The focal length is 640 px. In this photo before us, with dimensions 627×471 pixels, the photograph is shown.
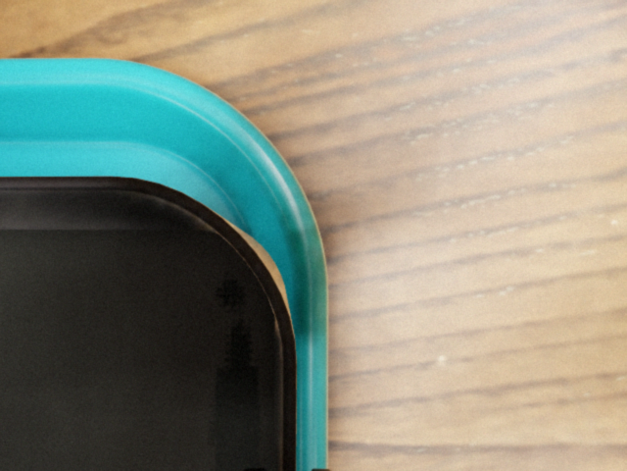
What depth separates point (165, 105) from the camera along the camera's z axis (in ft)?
0.431

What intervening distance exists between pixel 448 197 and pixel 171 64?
0.071 metres

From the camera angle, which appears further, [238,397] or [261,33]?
[261,33]

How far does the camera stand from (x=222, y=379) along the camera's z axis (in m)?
0.118

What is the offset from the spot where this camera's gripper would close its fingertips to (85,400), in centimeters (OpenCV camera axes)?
(-3.9, -1.0, 2.3)

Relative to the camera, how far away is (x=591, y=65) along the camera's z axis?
0.142 m

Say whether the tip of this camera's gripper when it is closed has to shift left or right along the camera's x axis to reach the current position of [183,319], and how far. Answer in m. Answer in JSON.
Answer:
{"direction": "left", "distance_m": 0.020}

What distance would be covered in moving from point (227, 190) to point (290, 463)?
7.8 cm

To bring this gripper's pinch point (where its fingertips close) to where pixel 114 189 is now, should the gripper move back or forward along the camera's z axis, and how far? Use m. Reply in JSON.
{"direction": "back", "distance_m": 0.017}

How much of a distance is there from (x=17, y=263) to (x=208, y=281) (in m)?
0.036

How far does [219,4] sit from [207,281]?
0.068 metres

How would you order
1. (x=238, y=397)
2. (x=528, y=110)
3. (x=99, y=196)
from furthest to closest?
1. (x=528, y=110)
2. (x=238, y=397)
3. (x=99, y=196)

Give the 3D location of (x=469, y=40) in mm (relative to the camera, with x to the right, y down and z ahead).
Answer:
(35, -43, 143)

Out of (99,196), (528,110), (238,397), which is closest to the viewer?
(99,196)

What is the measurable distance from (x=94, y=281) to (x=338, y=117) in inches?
2.55

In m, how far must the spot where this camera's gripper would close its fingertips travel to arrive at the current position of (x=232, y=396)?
0.026

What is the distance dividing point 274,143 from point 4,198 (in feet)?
0.236

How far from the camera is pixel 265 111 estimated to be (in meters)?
0.148

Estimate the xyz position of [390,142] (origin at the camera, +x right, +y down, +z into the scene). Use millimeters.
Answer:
(18, -21, 147)

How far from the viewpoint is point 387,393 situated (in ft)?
0.498

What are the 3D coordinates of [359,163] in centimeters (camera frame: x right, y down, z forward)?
(1.0, -1.7, 14.8)

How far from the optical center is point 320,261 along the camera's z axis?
5.16 inches

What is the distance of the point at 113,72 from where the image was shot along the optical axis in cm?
13.0

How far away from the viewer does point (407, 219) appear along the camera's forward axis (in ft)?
0.485

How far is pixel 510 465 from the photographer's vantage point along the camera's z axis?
0.151 m

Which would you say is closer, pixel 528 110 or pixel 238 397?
pixel 238 397
